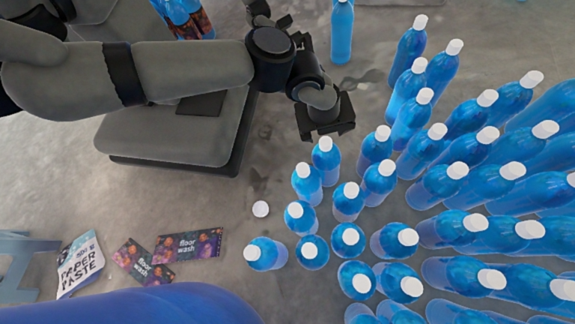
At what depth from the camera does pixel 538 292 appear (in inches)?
16.28

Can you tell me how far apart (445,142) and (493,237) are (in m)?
0.29

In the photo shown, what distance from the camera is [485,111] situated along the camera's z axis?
21.48 inches

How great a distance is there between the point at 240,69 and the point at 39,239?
3.376ft

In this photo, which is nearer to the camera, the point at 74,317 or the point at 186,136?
the point at 74,317

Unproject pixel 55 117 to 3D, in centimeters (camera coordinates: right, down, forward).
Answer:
(-21.5, -4.1, 22.0)

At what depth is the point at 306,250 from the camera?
0.46m

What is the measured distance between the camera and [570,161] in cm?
51.6

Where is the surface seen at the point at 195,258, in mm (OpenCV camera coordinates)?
(-291, 303, 748)

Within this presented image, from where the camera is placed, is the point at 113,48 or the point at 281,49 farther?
the point at 281,49

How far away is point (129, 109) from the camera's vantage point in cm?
78.1

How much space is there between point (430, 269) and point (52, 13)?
0.92 metres

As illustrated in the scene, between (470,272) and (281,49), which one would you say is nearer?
(281,49)

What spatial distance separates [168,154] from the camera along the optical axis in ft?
2.31

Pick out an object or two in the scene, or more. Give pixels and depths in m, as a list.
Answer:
- unlabelled blue bottle (277, 259): 0.556 m

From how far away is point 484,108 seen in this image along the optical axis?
0.54 metres

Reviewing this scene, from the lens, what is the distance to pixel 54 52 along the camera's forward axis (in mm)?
197

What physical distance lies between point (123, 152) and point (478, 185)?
0.97 meters
